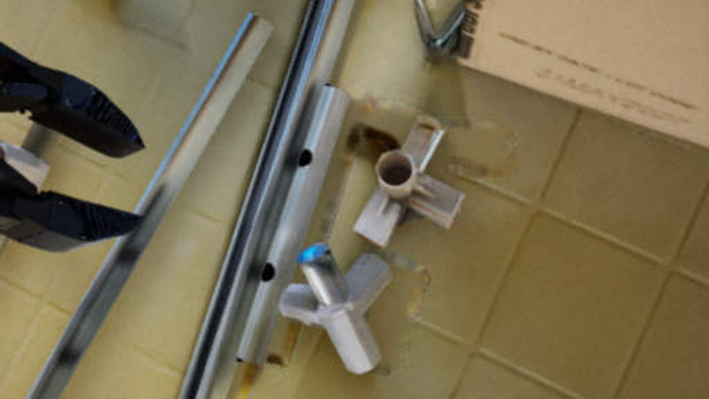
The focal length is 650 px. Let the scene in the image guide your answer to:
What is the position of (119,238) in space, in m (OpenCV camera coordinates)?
(-0.169, 0.028, 0.469)

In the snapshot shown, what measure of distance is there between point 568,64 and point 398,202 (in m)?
0.141

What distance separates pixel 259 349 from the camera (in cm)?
44.7

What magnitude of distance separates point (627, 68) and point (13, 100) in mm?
337

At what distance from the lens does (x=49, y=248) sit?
35.7 centimetres

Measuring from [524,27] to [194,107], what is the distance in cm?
24.2

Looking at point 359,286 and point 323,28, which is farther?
point 323,28

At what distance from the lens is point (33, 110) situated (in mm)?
366

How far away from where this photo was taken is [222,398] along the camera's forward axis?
0.451m

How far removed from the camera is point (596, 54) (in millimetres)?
366

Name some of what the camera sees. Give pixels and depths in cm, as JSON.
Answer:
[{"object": "silver nail clipper", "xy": [439, 36], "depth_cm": 47.5}, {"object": "pipe connector", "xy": [424, 194], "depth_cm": 44.3}, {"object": "thick long silver pole", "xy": [323, 61], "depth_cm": 46.9}]

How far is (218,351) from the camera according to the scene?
450 millimetres

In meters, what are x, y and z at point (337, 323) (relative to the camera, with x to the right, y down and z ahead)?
(-0.011, 0.079, 0.416)

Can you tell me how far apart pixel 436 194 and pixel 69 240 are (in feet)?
0.755

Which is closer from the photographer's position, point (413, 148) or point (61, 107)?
point (61, 107)

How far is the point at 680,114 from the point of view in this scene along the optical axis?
399 mm

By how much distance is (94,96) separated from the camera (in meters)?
0.394
